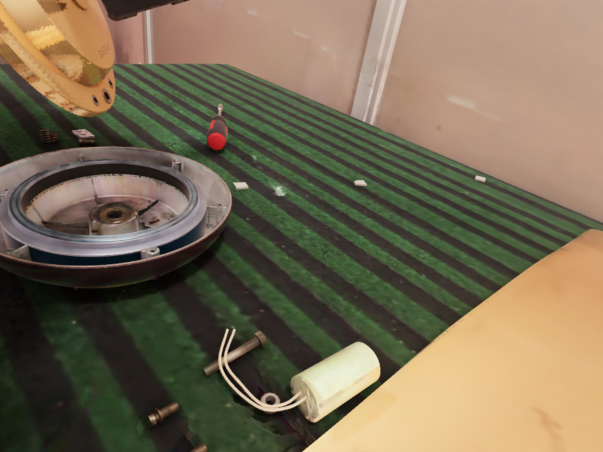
am i right that the long metal bolt at (260, 337) is further from camera than the pale green capacitor at (328, 383)
(1) Yes
(2) No
(1)

Could you estimate how far the screwdriver at (218, 136) is from the camera?
(1) 0.307 m
(2) 0.180 m
(3) 0.523 m
(4) 0.891 m
(3)

in the picture how much farther away the point at (350, 295) is than the point at (341, 399)
(1) 0.052 m
(2) 0.037 m
(3) 0.074 m
(4) 0.104 m
(4)

